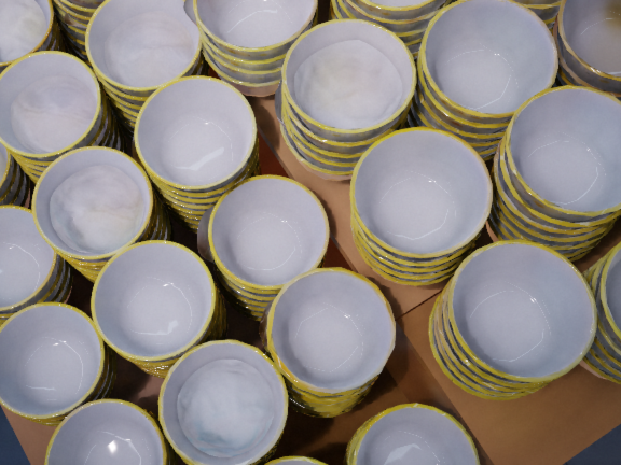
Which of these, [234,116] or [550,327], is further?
[234,116]

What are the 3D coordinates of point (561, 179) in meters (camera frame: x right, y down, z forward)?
(0.222, -0.047, 0.734)

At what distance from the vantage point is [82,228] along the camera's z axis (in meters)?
0.857

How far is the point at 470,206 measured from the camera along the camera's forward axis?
0.734 meters

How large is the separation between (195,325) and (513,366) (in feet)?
1.035

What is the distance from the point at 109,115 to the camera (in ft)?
2.926

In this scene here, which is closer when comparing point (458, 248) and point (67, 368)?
point (458, 248)

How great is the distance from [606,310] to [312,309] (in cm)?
28.5

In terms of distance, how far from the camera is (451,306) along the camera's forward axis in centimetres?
66.5

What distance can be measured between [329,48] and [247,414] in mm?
362

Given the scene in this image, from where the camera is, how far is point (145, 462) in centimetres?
85.0

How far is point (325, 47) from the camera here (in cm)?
77.0

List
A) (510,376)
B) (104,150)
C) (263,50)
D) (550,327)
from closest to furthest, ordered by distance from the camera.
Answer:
(510,376) < (550,327) < (263,50) < (104,150)

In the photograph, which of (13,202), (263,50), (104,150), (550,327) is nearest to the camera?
(550,327)

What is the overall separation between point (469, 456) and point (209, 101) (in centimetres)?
43.6

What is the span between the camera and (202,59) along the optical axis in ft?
2.781

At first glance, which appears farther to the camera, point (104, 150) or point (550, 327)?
point (104, 150)

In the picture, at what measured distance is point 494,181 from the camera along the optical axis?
743 mm

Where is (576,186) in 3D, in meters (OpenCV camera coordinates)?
(0.234, -0.040, 0.731)

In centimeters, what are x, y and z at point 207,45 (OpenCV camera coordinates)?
(-10.2, -18.5, 81.0)

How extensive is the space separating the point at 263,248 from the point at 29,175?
282mm

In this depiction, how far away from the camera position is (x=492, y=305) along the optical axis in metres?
0.726

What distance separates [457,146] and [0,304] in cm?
52.3
